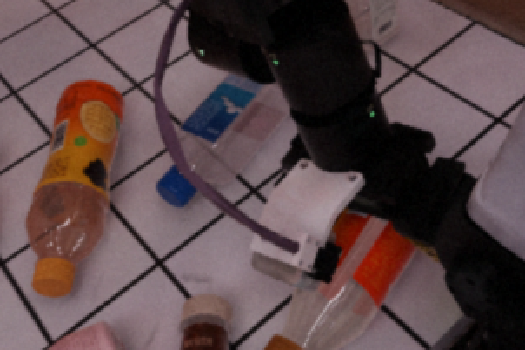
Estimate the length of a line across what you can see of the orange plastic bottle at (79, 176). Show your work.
Physical size ≈ 5.7 cm
Edge pixels: (43, 168), (109, 184)
Apparent size = √((109 - 43)² + (184 - 168)²) = 68 px
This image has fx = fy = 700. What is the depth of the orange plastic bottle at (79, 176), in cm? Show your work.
Distance = focal length × physical size / apparent size = 700 × 5.7 / 68 = 58.7 cm
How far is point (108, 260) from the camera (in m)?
0.585
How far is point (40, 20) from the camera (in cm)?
85.6
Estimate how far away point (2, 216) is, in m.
0.639
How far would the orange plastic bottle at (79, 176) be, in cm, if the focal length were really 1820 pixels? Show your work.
Distance = focal length × physical size / apparent size = 1820 × 5.7 / 68 = 152.6 cm
